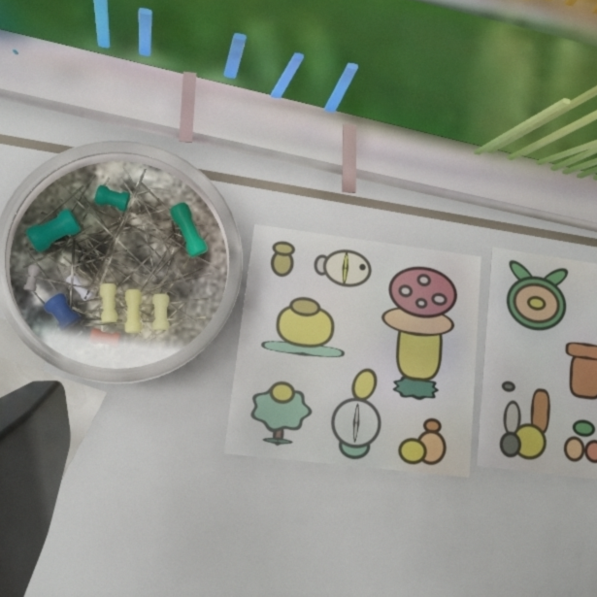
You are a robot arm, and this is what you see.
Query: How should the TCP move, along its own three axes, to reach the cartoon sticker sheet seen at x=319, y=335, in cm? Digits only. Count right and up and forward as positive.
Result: [-0.1, -3.9, 11.1]
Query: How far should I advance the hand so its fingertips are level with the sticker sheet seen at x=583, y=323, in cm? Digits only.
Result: 12.6
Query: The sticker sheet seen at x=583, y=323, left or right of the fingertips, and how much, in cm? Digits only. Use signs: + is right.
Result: 8.3
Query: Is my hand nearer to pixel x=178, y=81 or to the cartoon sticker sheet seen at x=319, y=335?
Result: cartoon sticker sheet seen at x=319, y=335
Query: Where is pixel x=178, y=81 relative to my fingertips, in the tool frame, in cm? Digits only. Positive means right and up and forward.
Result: [-4.3, 3.2, 13.5]
